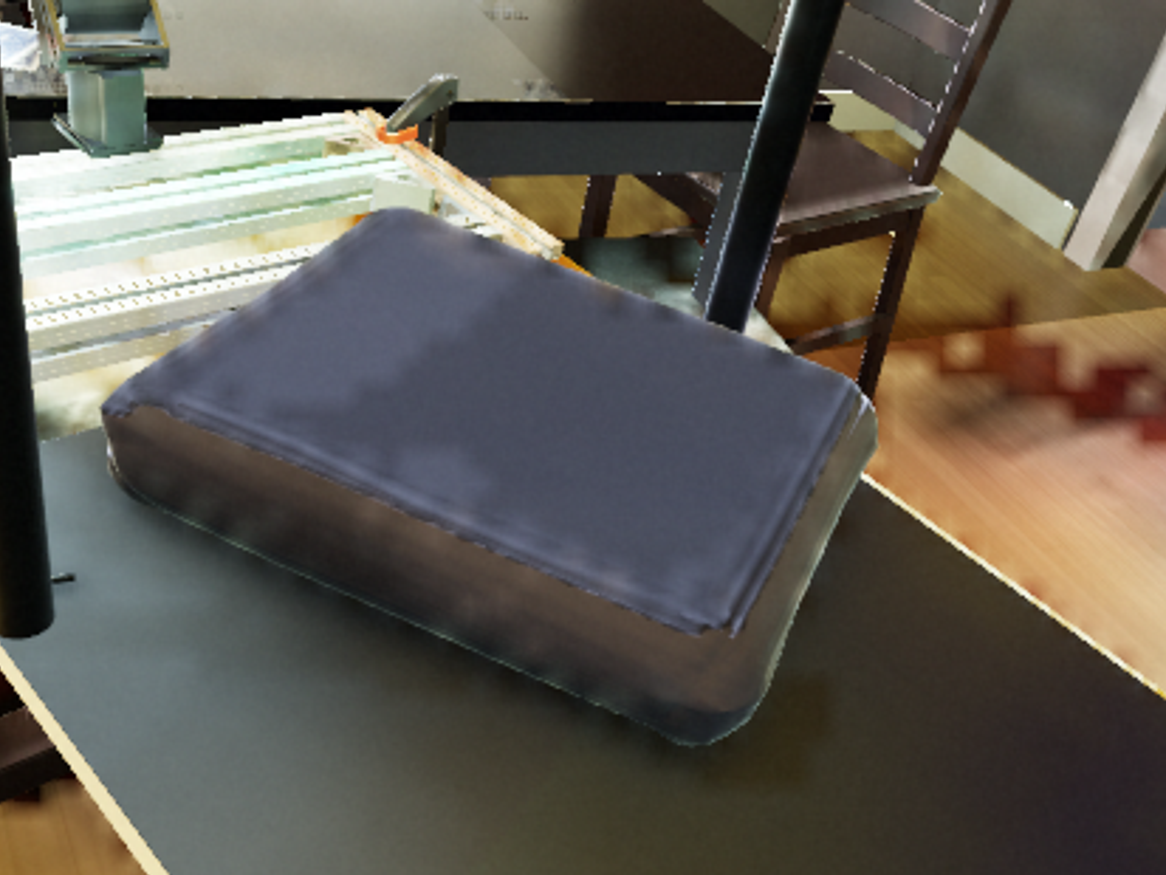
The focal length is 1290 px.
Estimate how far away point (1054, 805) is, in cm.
75.9
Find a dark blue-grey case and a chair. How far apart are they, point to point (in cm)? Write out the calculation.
Dark blue-grey case: pixel (388, 385), depth ≈ 78.9 cm
Chair: pixel (814, 215), depth ≈ 199.4 cm
Offset in the image plane ≈ 59.9 cm
Depth offset = 199.4 - 78.9 = 120.5 cm
Distance = √(offset in the image plane² + depth offset²) = √(59.9² + 120.5²) = 134.6 cm
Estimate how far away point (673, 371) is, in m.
0.868
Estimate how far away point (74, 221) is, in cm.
95.8
